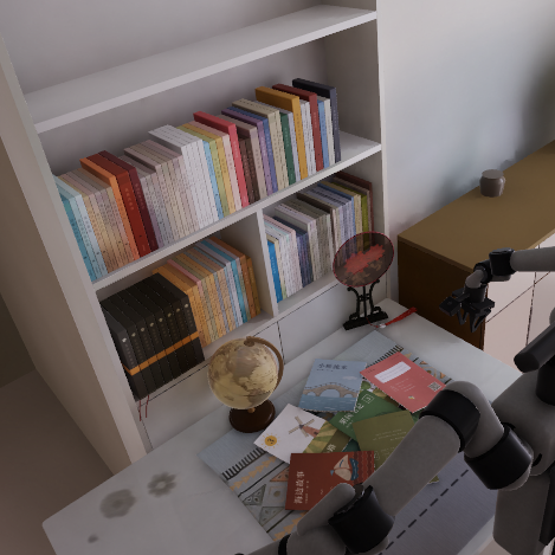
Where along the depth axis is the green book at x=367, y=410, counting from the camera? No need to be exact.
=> 1.8 metres
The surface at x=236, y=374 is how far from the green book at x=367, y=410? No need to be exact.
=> 0.4 metres
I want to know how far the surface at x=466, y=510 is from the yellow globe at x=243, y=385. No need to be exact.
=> 0.6 metres
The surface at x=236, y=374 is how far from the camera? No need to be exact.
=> 1.6 metres
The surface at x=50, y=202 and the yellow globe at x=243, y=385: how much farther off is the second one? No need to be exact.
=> 0.3 metres
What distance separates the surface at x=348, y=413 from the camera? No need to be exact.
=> 1.8 metres
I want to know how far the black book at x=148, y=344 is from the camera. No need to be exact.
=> 1.6 metres
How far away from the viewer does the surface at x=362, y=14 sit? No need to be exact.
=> 1.6 metres
